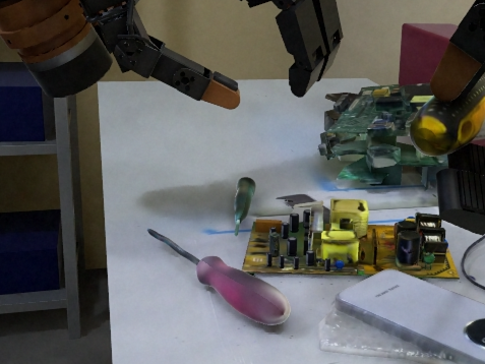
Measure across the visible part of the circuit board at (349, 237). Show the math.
Physical span ~ 19.9 cm
Edge pixels: (250, 234), (446, 240)
Span in pixels = sqrt((446 - 250)**2 + (240 - 234)**2) = 196 px
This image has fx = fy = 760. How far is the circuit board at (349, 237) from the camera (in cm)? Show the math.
Distance from the camera = focal length * physical span / span in pixels = 760 * 19.9 / 196 = 77.2 cm
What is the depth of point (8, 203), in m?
2.286
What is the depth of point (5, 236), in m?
2.058
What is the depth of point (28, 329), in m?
2.044
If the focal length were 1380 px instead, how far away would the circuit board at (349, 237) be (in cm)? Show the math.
Distance from the camera = focal length * physical span / span in pixels = 1380 * 19.9 / 196 = 140.1 cm
